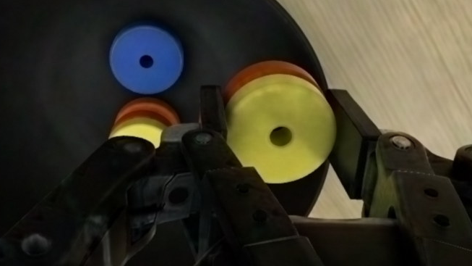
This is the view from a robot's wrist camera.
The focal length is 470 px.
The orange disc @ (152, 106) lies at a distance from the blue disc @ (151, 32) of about 0.04m.
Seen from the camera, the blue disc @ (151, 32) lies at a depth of 0.23m.
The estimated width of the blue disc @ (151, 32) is 0.04m.
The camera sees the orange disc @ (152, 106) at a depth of 0.25m.
